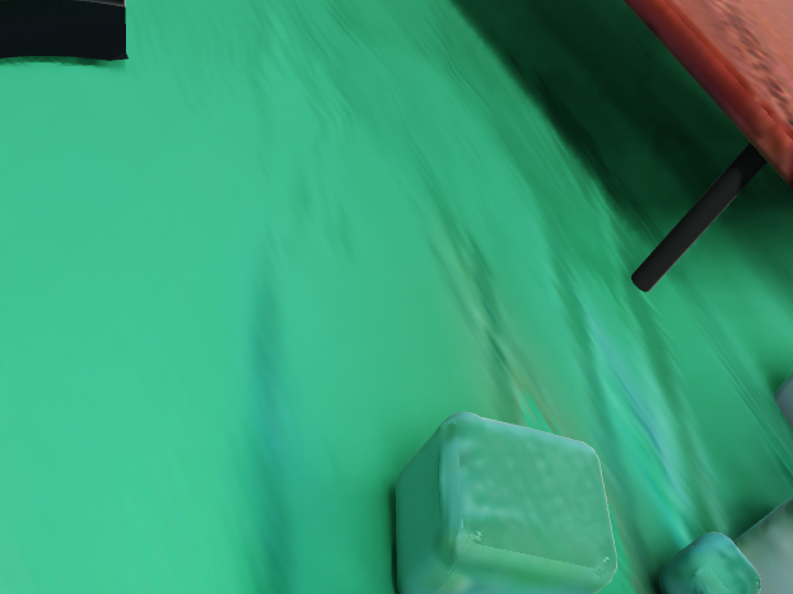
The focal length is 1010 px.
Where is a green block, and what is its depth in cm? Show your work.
Pixel: (517, 531)
Edges: (395, 503), (614, 541)
Size in the image = √((614 − 395)² + (541 − 503)²) = 222 px
Real size ≈ 5.0 cm
Distance = focal length × real size ÷ size in the image = 1010 × 5.0 ÷ 222 = 22.7 cm
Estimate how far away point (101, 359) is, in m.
0.224
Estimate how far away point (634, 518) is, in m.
0.278
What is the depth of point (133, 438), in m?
0.216
